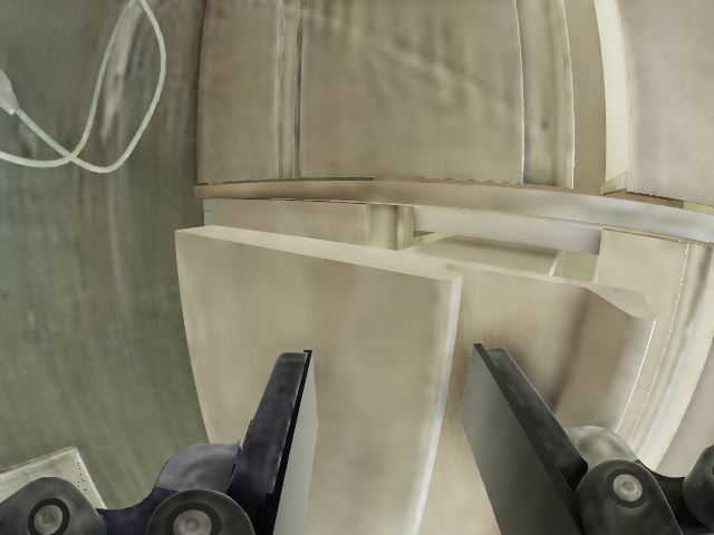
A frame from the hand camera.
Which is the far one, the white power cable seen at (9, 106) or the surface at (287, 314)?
Farther: the white power cable seen at (9, 106)
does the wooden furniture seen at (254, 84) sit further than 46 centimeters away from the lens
no
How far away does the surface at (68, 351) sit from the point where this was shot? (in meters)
0.35 meters from the camera.
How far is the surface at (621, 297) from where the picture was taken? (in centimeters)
5 centimeters or so.
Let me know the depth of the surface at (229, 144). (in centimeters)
I'd estimate 42 centimeters.
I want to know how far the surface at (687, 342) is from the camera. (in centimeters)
Depth: 17 centimeters.
